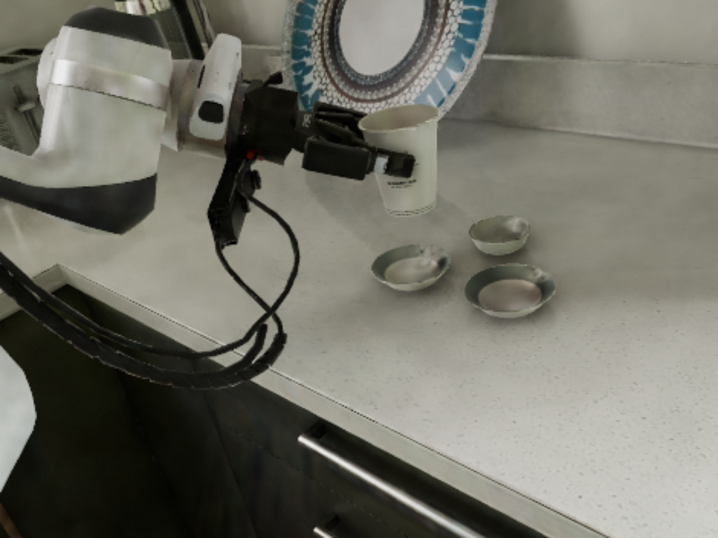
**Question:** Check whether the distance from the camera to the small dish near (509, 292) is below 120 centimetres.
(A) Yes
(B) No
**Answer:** A

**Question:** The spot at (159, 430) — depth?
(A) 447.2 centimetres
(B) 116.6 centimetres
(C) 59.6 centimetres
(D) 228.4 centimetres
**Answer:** B

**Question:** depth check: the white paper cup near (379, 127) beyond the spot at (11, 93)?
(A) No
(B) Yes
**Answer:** A

